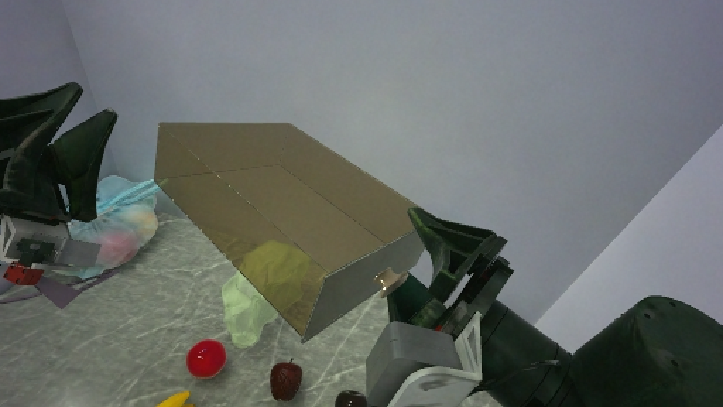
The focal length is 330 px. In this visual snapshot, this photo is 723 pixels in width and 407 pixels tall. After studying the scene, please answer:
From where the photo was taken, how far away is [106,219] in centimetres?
79.3

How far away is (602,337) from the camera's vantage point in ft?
0.602

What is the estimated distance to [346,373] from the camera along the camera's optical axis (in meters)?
0.729

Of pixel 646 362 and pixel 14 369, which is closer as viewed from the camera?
pixel 646 362

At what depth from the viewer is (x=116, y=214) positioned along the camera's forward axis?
812 millimetres

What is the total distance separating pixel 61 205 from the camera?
36.2cm

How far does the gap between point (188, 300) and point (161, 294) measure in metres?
0.064

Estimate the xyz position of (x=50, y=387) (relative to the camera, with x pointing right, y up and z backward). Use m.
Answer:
(-0.569, -0.337, -0.610)

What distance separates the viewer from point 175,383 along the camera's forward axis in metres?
0.653

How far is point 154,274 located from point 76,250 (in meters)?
0.576

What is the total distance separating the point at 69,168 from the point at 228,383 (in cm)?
50.7

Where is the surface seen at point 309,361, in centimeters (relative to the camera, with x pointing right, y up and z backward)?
(-11.4, -34.7, -73.5)

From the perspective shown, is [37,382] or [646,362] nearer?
[646,362]

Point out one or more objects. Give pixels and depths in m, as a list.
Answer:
- red fake fruit [211, 352]: 0.645 m
- dark red brown fruit [280, 375]: 0.645 m
- transparent brown box [312, 226]: 0.237 m

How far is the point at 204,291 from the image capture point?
2.669ft

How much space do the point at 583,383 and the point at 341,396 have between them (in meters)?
0.553

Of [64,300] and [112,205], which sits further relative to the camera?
[112,205]

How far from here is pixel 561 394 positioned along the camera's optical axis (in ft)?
0.659
